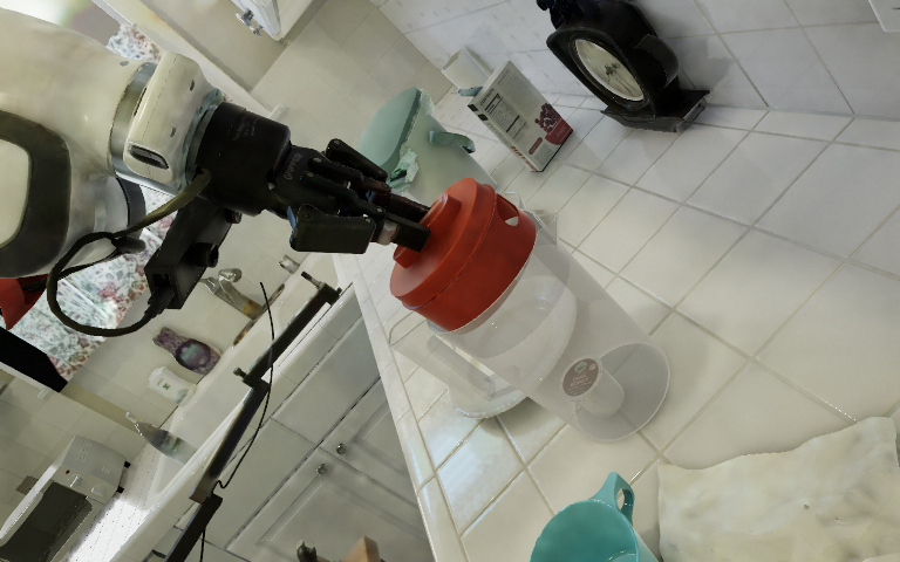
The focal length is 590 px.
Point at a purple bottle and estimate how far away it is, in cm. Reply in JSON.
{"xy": [195, 354], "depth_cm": 199.1}
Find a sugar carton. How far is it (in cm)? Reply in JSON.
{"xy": [530, 124], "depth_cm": 100.7}
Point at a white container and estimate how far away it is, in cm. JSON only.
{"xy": [172, 385], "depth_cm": 197.5}
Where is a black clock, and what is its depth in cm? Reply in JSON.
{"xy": [600, 28], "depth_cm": 71.4}
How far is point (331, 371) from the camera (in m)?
1.482
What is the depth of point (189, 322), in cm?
199.9
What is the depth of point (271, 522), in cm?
158.3
